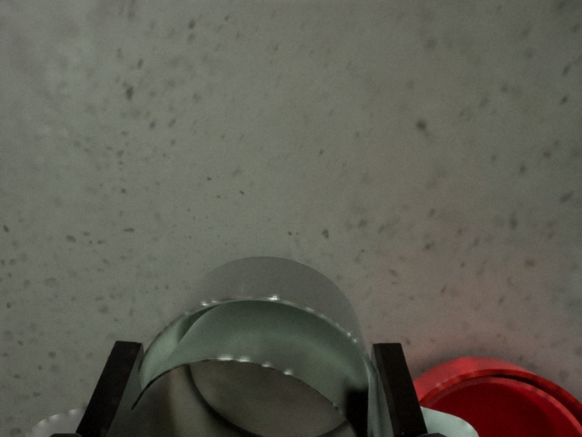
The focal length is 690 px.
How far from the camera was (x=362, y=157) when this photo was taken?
10.48 inches

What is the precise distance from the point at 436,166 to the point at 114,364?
15.2cm

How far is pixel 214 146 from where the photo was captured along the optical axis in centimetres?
26.8

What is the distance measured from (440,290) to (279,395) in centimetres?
10.0

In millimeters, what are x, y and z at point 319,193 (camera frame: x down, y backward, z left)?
(-10, -267, -11)

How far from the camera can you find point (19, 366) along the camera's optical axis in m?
0.271

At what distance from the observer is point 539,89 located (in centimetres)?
26.4

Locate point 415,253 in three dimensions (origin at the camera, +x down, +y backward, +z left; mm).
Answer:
(14, -265, -48)

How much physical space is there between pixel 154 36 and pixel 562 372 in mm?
205

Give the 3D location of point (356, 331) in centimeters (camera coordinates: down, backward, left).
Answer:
(2.9, -17.7, -1.7)

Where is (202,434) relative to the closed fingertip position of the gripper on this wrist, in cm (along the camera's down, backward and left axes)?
(2.1, -0.7, 1.6)

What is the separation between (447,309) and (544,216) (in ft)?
0.169

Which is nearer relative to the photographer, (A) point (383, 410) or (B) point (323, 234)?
(A) point (383, 410)

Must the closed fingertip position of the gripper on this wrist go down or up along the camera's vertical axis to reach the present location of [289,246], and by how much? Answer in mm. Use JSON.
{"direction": "up", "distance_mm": 28}

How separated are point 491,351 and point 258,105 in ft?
0.430

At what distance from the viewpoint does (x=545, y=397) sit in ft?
0.742

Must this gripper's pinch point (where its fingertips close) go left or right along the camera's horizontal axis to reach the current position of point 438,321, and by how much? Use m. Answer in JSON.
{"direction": "right", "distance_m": 0.065}

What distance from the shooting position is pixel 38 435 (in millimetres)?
146

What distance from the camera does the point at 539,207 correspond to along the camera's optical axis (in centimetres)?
26.4

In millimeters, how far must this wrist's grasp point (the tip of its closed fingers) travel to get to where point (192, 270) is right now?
92

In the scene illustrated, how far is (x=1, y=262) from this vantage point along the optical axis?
27.1cm

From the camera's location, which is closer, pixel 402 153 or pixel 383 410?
pixel 383 410

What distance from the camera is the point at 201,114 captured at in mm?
269

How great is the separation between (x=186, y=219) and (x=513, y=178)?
12.7cm

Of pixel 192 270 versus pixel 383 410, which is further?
pixel 192 270
